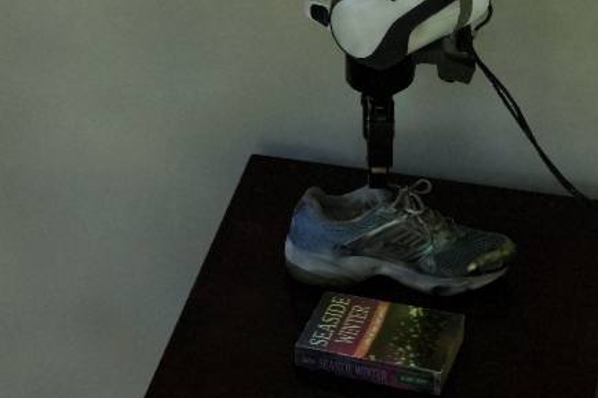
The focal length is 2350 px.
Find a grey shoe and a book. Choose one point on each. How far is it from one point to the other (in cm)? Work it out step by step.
Grey shoe: pixel (393, 226), depth ≈ 270.7 cm
Book: pixel (343, 343), depth ≈ 262.2 cm
Difference in the image plane ≈ 14.5 cm
Depth difference = 270.7 - 262.2 = 8.5 cm
Total distance = √(difference in the image plane² + depth difference²) = √(14.5² + 8.5²) = 16.8 cm
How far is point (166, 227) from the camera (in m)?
3.12
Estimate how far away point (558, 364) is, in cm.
265.6
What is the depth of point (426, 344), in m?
2.62
